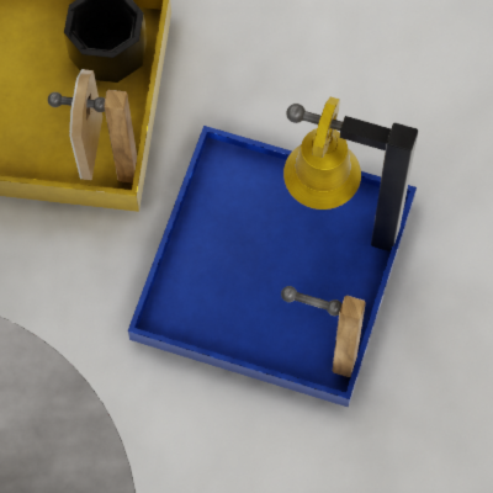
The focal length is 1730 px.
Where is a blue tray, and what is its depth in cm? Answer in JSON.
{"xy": [206, 280], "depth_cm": 88.3}
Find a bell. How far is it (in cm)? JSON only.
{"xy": [317, 159], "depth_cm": 81.0}
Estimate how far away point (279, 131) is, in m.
0.924
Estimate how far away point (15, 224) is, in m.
0.905
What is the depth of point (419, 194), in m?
0.909
